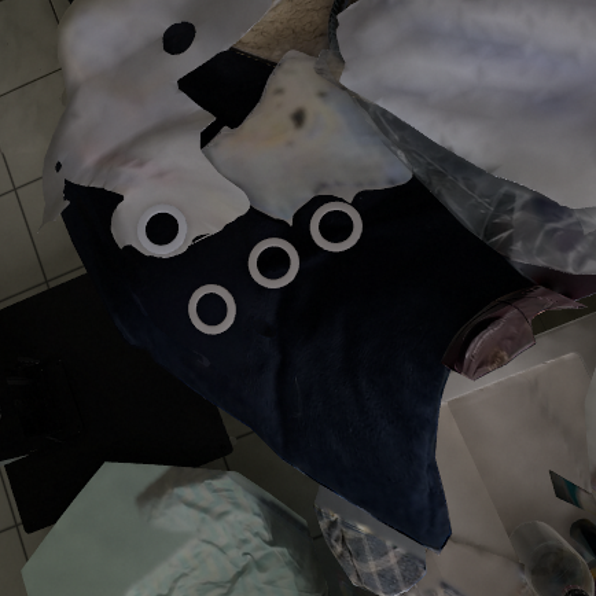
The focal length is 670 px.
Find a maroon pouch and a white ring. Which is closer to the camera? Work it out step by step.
Maroon pouch: pixel (506, 317), depth ≈ 60.0 cm
White ring: pixel (183, 221), depth ≈ 74.3 cm
Compare the depths: 60.0 < 74.3
Closer to the camera: maroon pouch
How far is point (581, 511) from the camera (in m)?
1.037
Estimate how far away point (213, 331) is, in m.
0.764
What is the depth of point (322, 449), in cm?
74.6
